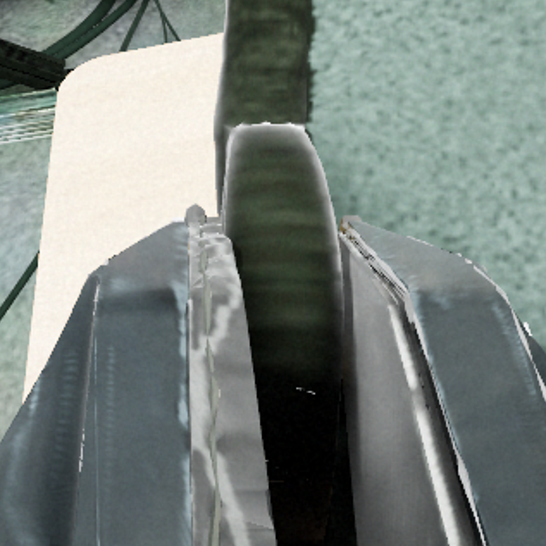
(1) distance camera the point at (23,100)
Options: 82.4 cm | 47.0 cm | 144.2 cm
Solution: 144.2 cm
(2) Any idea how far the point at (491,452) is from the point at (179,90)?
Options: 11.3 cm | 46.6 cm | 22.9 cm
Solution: 46.6 cm
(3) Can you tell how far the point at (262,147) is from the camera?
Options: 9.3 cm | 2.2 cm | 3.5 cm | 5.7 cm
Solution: 9.3 cm
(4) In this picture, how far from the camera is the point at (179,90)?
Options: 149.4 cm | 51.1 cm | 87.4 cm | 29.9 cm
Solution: 51.1 cm
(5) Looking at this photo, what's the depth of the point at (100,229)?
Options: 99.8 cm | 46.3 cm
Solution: 46.3 cm
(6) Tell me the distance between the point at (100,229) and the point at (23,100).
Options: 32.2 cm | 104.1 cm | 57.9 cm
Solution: 104.1 cm
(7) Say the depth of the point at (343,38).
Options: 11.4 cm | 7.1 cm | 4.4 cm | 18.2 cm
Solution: 11.4 cm
